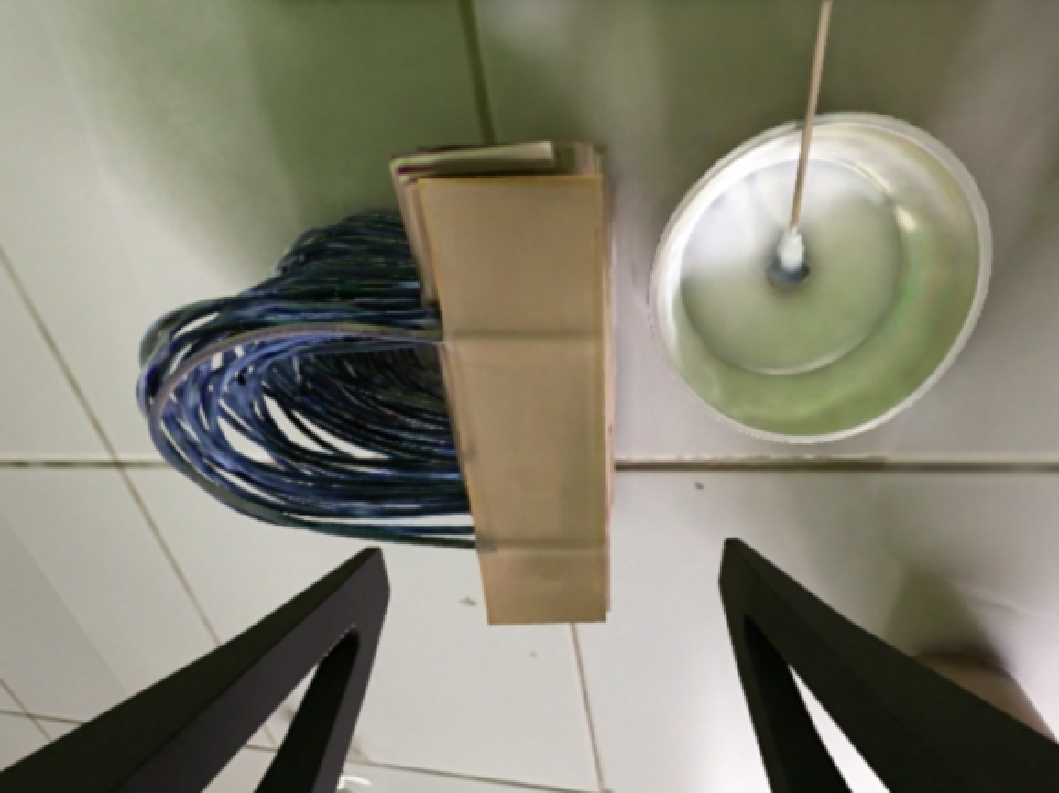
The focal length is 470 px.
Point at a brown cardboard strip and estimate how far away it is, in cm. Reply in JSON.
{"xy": [490, 240], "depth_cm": 12.0}
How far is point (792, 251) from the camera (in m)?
0.173
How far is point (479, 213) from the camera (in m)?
0.117
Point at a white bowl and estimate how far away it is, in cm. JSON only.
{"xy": [863, 259], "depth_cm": 18.3}
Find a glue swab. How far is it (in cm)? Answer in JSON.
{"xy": [783, 273], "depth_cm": 18.2}
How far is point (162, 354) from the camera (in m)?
0.153
